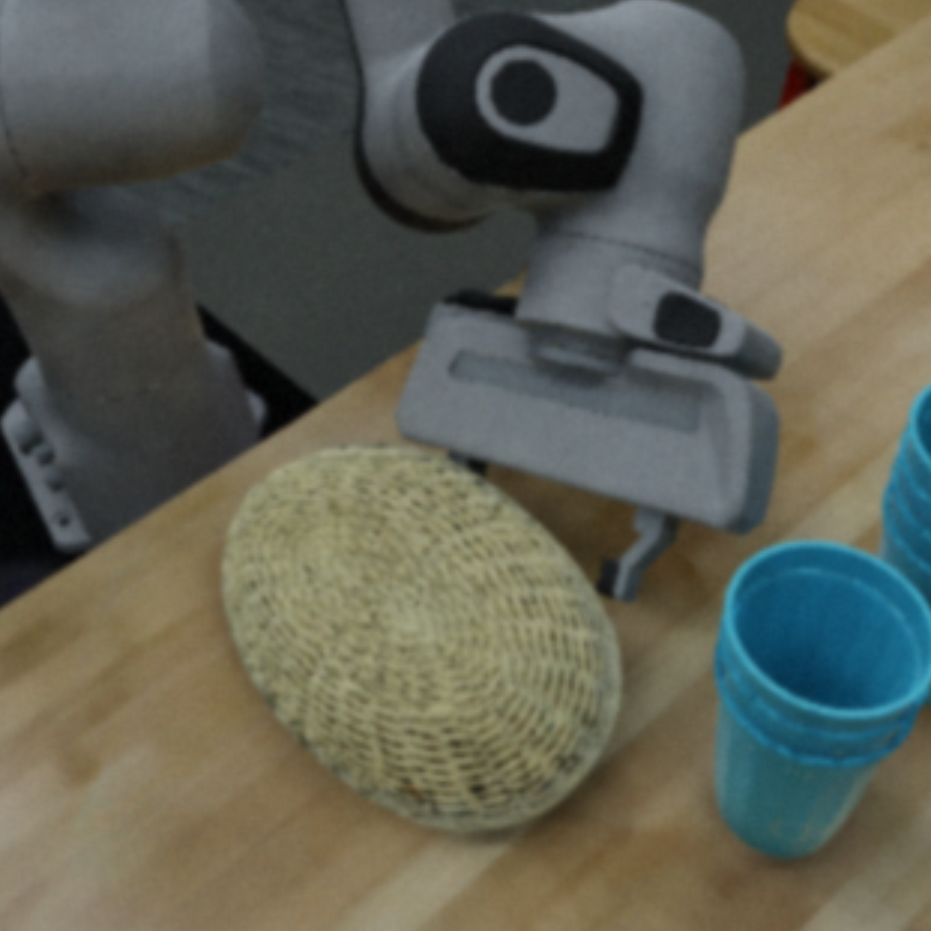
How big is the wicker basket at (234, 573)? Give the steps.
Actual size ≈ 21.0 cm
Edges: (266, 480), (573, 787)
Size in pixels = √((573 − 266)² + (787 − 480)²) = 434 px
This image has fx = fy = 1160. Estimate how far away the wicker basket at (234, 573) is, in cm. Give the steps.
Depth = focal length × actual size ÷ size in pixels = 1160 × 21.0 ÷ 434 = 56.1 cm
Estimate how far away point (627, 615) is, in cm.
62.2
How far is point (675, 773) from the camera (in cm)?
55.7
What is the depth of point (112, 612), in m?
0.663
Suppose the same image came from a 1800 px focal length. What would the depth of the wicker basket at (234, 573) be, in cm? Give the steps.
Depth = focal length × actual size ÷ size in pixels = 1800 × 21.0 ÷ 434 = 87.1 cm
